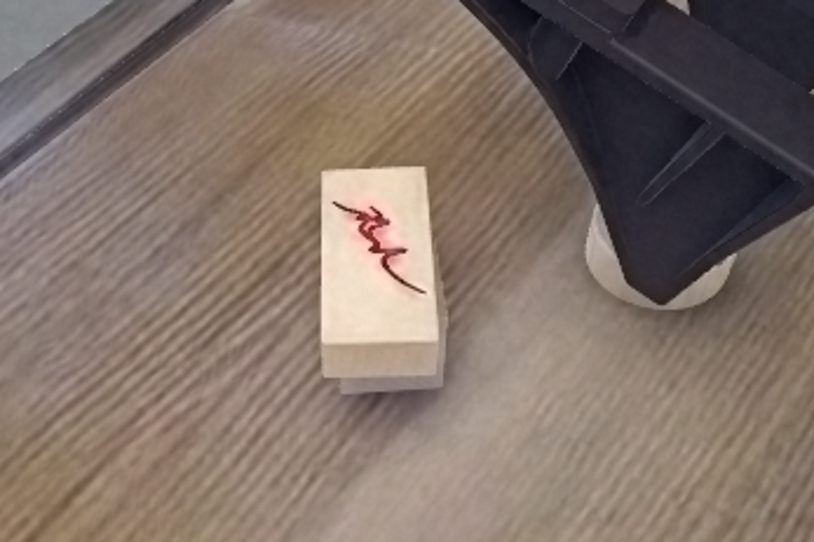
- Is the breadth of the flat wooden block @ (x=362, y=332) smaller than 2 inches? (Y/N)
- Y
